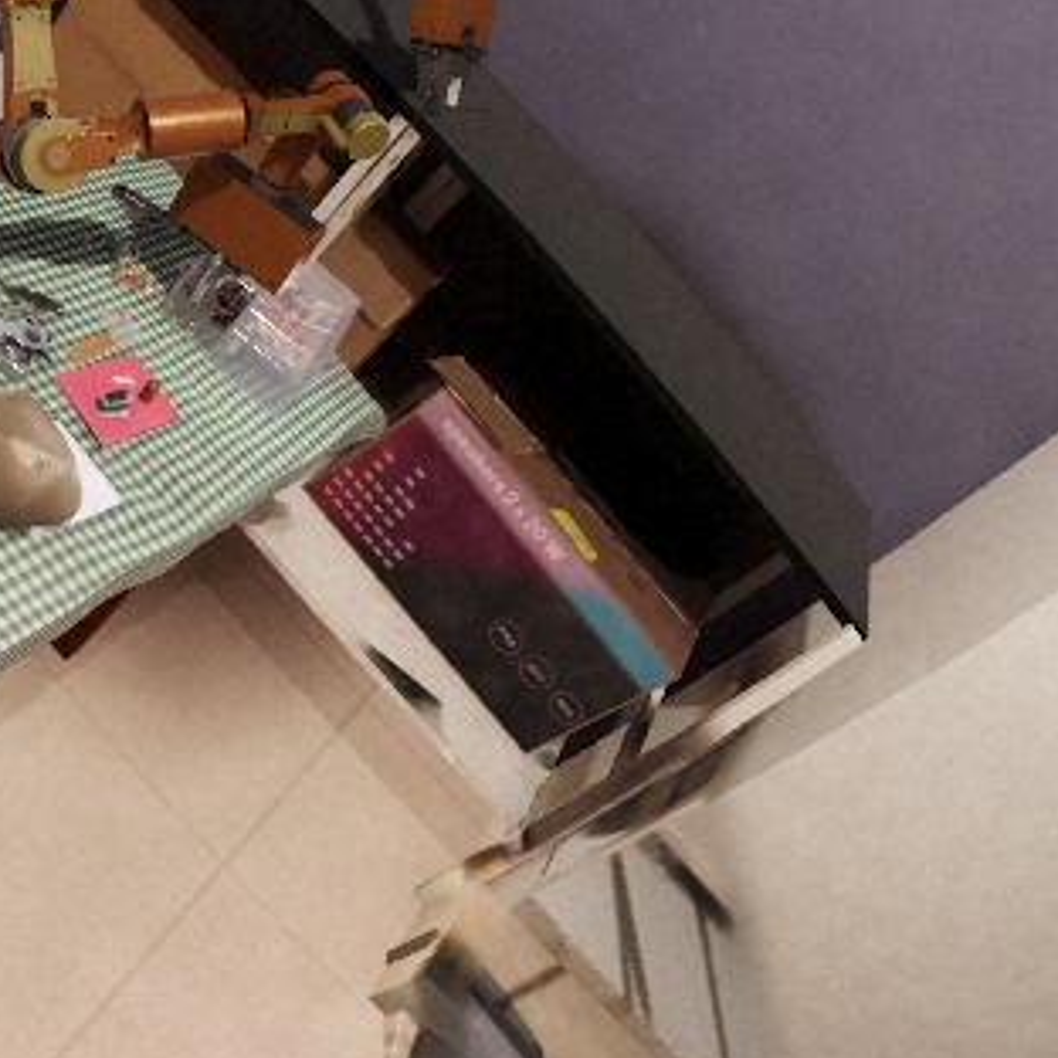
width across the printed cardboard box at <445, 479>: 0.40 meters.
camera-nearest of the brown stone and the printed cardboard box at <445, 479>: The brown stone.
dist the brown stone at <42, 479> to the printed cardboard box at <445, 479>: 1.02 meters.
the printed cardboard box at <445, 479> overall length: 0.61 meters.
